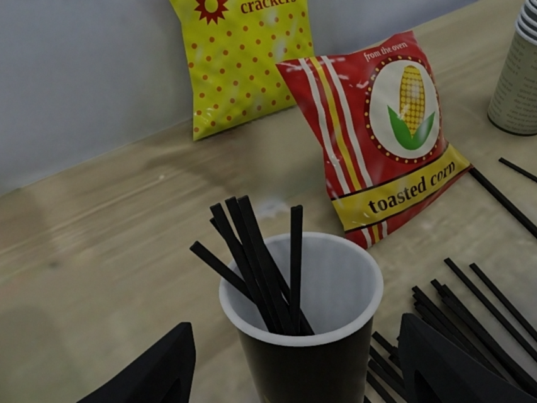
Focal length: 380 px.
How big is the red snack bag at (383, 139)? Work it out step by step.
True span ≈ 13.0 cm
Edges: (349, 54), (415, 215)
Span in the image = √((415 − 349)² + (215 − 54)²) = 174 px
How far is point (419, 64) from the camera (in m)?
0.264
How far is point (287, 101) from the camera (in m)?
0.380
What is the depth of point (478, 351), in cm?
22.7
